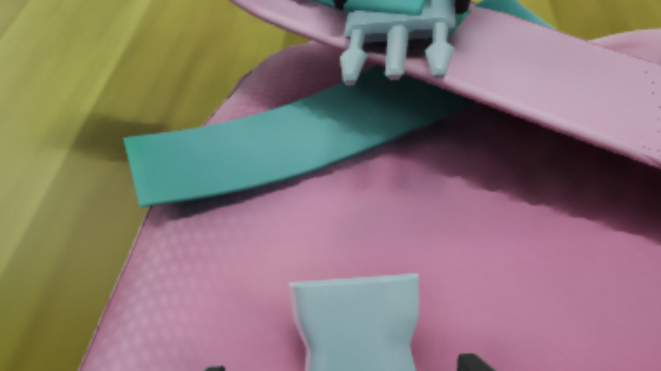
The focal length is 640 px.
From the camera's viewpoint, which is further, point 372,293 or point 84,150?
point 84,150

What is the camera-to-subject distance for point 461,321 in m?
0.14

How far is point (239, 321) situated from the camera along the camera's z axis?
149 mm

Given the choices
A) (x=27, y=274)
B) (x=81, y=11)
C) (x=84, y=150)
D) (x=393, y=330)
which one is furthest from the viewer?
(x=81, y=11)

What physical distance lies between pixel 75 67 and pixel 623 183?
26.2 centimetres

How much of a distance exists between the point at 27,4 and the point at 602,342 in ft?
1.18

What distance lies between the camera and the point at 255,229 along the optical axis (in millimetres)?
165

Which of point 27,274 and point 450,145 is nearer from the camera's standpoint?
point 450,145

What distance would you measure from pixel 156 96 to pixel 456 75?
7.40 inches

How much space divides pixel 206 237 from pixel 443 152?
0.224ft

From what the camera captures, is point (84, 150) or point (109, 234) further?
point (84, 150)

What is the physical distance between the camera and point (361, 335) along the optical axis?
0.12m

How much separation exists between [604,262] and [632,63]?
0.201ft

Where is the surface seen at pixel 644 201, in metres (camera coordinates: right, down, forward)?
(0.083, 0.004, 0.167)

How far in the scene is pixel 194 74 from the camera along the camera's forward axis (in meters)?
0.31

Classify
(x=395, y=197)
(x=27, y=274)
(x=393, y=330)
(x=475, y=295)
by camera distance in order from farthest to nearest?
(x=27, y=274) > (x=395, y=197) > (x=475, y=295) > (x=393, y=330)

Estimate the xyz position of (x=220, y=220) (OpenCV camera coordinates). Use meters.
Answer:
(-0.029, 0.009, 0.168)

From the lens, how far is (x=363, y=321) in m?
0.12

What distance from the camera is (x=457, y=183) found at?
16.9 cm

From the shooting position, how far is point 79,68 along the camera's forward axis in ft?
1.05

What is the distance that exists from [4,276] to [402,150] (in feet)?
0.49

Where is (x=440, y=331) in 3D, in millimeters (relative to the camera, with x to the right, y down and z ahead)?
(25, 33, 141)

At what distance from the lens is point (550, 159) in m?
0.17
